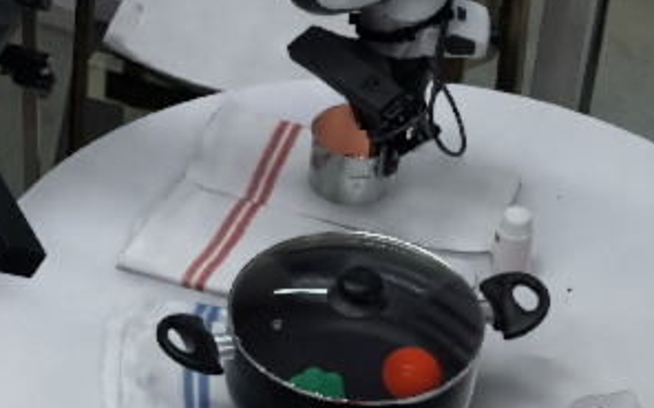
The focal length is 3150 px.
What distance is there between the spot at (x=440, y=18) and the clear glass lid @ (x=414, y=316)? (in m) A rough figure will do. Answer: 0.3 meters
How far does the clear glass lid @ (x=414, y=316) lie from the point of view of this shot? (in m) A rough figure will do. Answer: 2.9 meters
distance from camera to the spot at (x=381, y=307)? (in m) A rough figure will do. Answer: 2.9 meters
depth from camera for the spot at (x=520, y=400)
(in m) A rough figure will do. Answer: 3.1 meters
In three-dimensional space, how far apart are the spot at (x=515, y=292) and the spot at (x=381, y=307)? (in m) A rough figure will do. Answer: 0.3 meters
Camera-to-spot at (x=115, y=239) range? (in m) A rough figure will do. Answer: 3.2 meters
